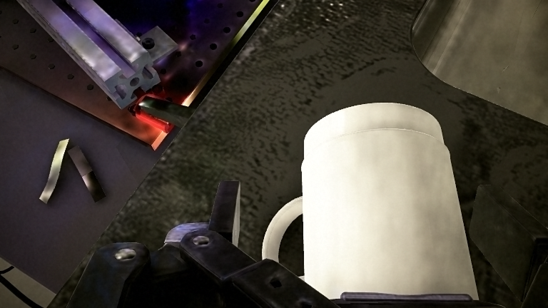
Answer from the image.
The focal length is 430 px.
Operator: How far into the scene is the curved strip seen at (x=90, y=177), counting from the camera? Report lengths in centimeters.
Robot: 38
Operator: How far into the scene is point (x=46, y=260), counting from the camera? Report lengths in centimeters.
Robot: 35
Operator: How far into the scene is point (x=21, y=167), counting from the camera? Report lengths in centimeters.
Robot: 39
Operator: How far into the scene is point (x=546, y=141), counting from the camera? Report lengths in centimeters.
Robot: 25
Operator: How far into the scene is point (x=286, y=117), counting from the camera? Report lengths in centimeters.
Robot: 26
